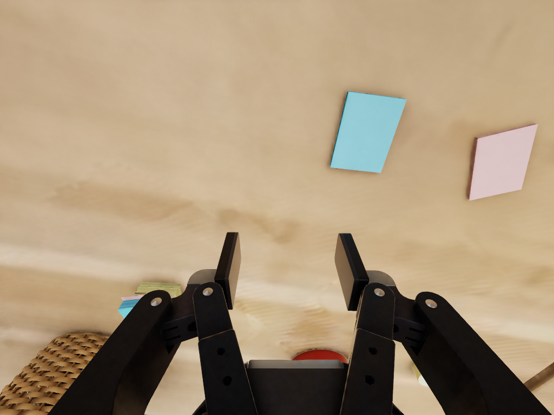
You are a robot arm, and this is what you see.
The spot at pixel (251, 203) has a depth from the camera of 20.8 centimetres.
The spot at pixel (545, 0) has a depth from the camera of 14.2 centimetres.
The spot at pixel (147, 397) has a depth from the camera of 9.1 centimetres.
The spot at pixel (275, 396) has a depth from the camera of 7.4 centimetres.
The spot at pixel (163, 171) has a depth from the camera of 19.3 centimetres.
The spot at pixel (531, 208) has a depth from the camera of 21.1 centimetres.
